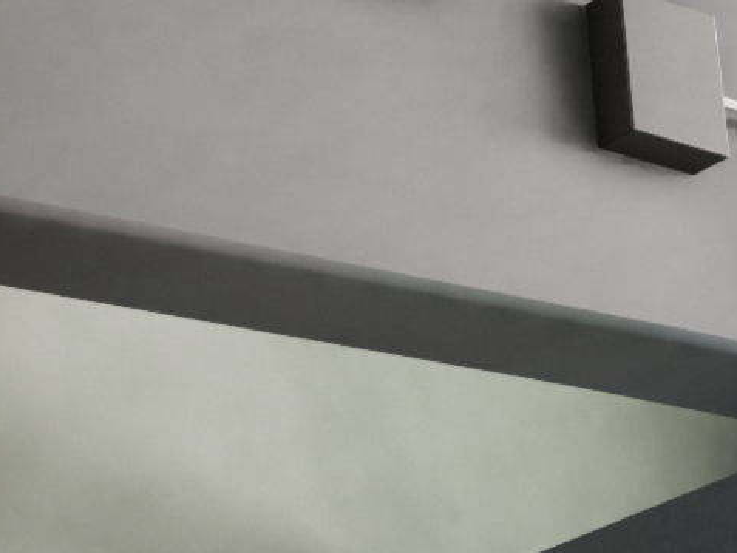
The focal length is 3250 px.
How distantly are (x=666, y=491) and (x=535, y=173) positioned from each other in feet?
3.75

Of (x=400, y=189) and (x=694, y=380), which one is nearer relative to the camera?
(x=400, y=189)

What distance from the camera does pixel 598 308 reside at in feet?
1.89

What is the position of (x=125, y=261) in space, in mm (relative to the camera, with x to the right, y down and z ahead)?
(-39, -2, 528)

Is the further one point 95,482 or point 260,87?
point 95,482

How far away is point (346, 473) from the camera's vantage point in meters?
1.57

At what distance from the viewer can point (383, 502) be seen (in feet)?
5.18

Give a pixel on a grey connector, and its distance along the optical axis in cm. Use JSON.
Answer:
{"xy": [629, 65], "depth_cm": 58.8}

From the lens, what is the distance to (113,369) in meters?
1.50

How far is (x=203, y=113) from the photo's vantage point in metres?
0.53

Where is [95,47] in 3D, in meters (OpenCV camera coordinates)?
(-0.044, -0.037, 0.522)

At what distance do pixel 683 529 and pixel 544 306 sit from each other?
869 mm

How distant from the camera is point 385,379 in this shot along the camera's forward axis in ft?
5.27

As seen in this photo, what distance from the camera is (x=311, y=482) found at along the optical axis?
155.2 cm

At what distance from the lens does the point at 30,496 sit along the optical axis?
1.45m

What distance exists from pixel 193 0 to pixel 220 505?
0.99m

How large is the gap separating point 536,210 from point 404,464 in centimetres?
102.5

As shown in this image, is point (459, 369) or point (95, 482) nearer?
point (95, 482)
